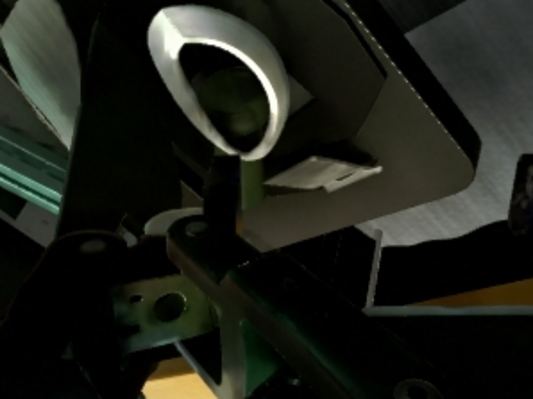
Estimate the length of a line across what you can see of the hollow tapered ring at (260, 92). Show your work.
True span ≈ 5.2 cm
Opposite edges: (189, 119), (282, 62)
Apparent span = √((282 − 189)² + (119 − 62)²) = 109 px
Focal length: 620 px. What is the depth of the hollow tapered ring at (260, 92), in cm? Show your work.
Distance from the camera = focal length × true span / apparent span = 620 × 5.2 / 109 = 29.6 cm
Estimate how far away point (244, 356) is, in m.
0.097
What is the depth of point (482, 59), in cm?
126.1
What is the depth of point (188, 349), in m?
0.119
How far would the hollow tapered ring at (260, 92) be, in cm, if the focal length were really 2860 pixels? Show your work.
Distance from the camera = focal length × true span / apparent span = 2860 × 5.2 / 109 = 136.4 cm
